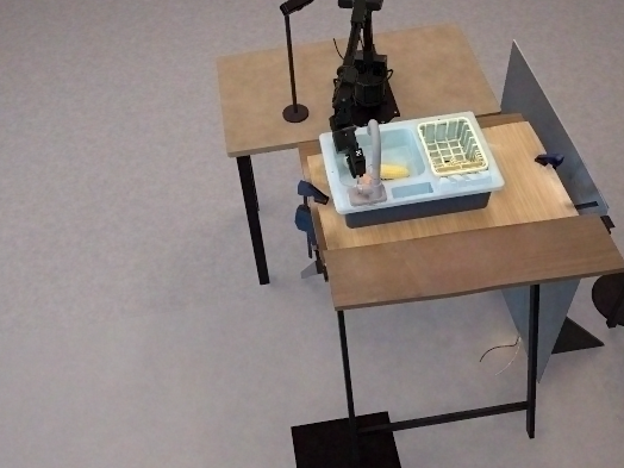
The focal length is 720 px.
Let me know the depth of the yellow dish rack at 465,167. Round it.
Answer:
approx. 1.7 meters
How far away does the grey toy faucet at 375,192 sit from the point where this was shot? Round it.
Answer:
approx. 1.6 meters
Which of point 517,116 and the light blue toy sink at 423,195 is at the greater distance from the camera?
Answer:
point 517,116
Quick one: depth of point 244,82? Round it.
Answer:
approx. 2.2 meters
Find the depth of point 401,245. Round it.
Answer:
approx. 1.5 meters
